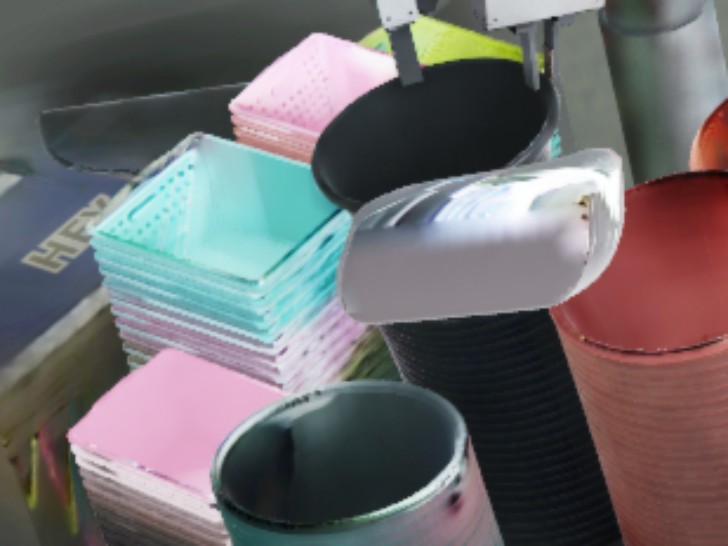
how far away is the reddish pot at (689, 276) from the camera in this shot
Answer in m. 4.28
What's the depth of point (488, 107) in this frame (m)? 4.44
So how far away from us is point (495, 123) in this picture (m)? 4.44
